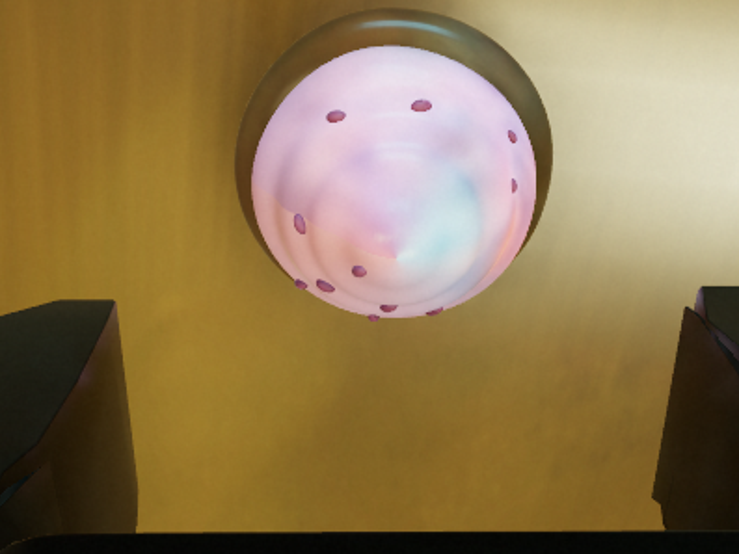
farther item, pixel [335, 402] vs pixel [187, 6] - pixel [335, 402]
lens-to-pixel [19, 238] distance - 185mm
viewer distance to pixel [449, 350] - 196mm
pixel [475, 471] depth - 211mm
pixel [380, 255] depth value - 124mm
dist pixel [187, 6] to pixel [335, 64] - 44mm
